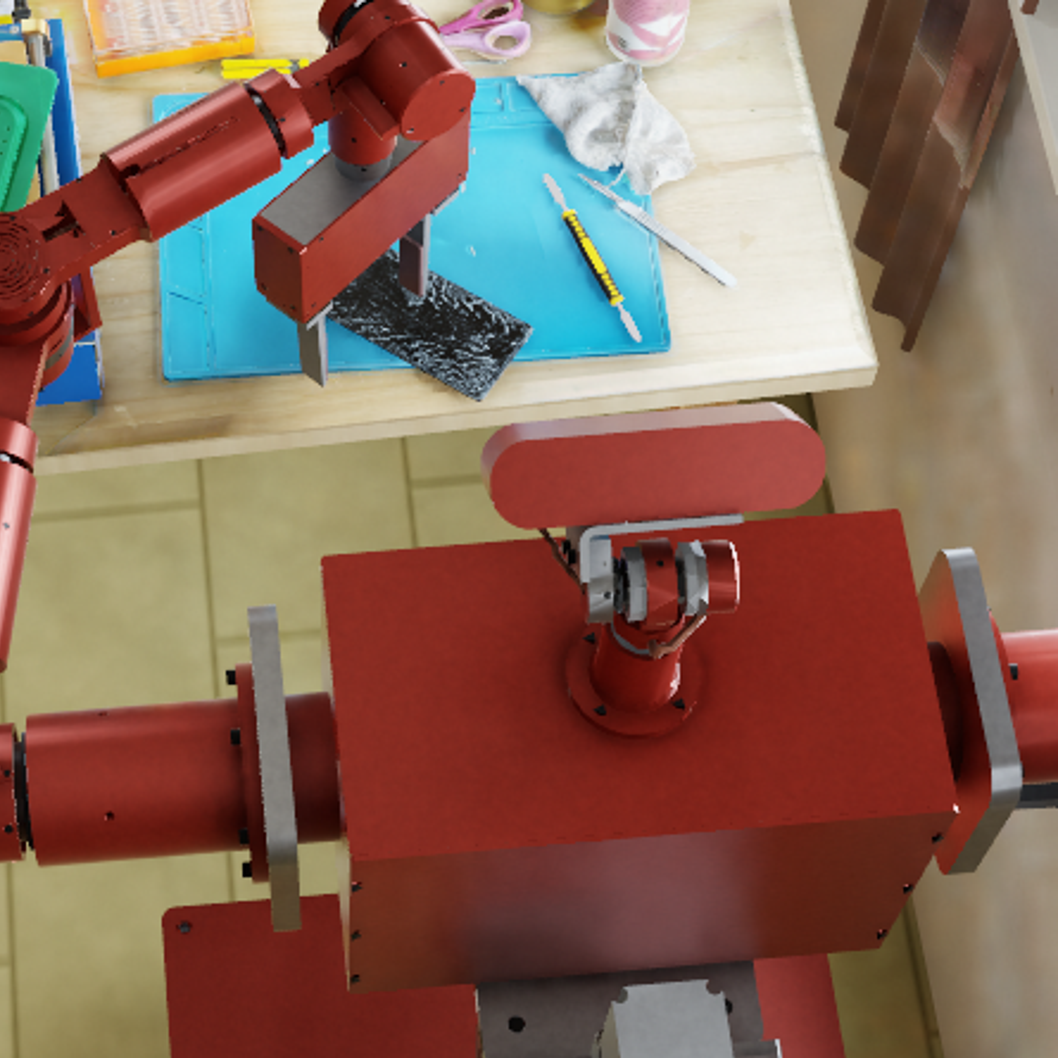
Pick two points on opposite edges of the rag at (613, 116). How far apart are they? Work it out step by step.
Real size ~ 7.4 cm
Edges: (570, 149), (648, 91)
Apparent size = sqrt((648 - 570)**2 + (149 - 91)**2) = 97 px
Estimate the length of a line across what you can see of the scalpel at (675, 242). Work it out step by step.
Real size ~ 13.9 cm
Edges: (579, 173), (734, 285)
Apparent size = sqrt((734 - 579)**2 + (285 - 173)**2) = 191 px
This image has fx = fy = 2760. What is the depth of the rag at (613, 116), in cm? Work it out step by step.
Depth = focal length * real size / apparent size = 2760 * 7.4 / 97 = 210.6 cm
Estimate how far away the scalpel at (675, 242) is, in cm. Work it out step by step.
Depth = focal length * real size / apparent size = 2760 * 13.9 / 191 = 200.9 cm
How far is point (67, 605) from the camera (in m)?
2.783
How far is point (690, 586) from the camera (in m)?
1.276
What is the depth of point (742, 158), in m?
2.010
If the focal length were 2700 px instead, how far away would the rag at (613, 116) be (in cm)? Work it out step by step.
Depth = focal length * real size / apparent size = 2700 * 7.4 / 97 = 206.0 cm
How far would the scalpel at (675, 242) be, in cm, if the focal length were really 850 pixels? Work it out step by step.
Depth = focal length * real size / apparent size = 850 * 13.9 / 191 = 61.9 cm
